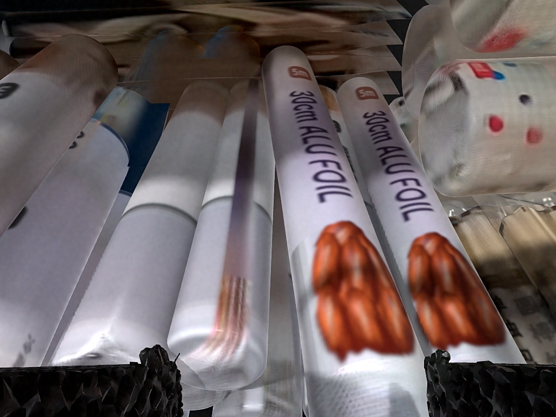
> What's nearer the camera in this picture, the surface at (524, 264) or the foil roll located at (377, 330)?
the foil roll located at (377, 330)
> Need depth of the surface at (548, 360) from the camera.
approximately 0.172 m
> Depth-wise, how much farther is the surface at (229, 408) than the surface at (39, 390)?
approximately 0.144 m
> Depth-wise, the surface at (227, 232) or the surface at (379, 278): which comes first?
the surface at (379, 278)
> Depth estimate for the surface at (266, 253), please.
approximately 0.204 m
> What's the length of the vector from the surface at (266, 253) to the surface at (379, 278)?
approximately 0.077 m
